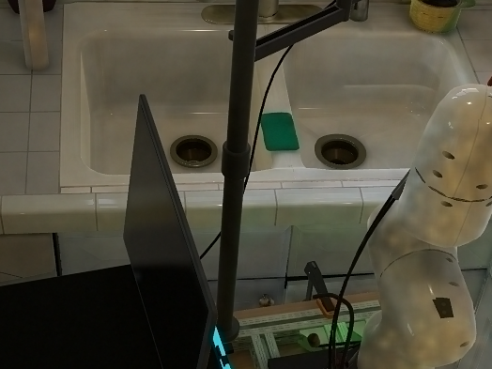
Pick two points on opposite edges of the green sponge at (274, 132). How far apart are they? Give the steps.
Actual span: about 6.3 cm
Endpoints: (262, 135), (294, 128)
Span in pixels = sqrt((294 - 262)^2 + (135 - 128)^2) = 33 px
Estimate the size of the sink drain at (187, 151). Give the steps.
Actual span: about 9.9 cm
Endpoints: (170, 151), (217, 151)
Span in pixels = 217 - 170 = 47 px
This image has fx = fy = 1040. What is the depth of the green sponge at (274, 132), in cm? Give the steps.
Depth = focal length * actual span / span in pixels = 1040 * 6.3 / 33 = 198.5 cm
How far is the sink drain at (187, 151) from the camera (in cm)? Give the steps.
Depth = focal length * actual span / span in pixels = 1040 * 9.9 / 47 = 219.1 cm
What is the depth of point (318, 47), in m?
2.23
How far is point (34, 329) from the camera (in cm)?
141.6
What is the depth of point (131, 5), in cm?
219.5
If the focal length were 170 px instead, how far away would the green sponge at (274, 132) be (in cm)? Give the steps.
Depth = focal length * actual span / span in pixels = 170 * 6.3 / 33 = 32.5 cm
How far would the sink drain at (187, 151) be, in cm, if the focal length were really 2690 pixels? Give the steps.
Depth = focal length * actual span / span in pixels = 2690 * 9.9 / 47 = 566.6 cm
